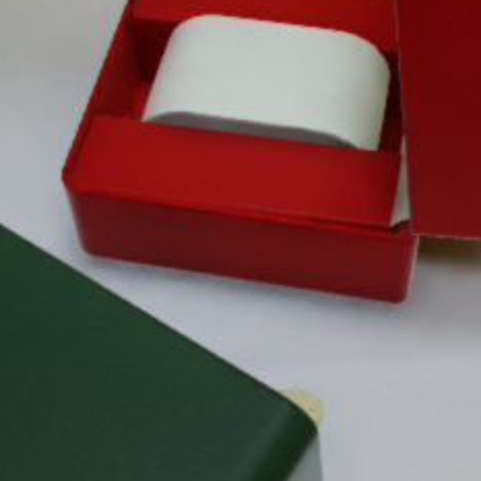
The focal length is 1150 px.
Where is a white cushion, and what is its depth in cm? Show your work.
Location: (285, 62)
Opposite edges: (159, 65), (387, 94)
Size in the image = sqrt((387 - 159)^2 + (94 - 65)^2) = 230 px
Real size ≈ 7.3 cm
Distance from the camera = focal length * real size / size in the image = 1150 * 7.3 / 230 = 36.5 cm
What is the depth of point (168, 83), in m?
0.36
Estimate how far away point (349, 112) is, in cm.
35.1
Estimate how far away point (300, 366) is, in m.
0.34
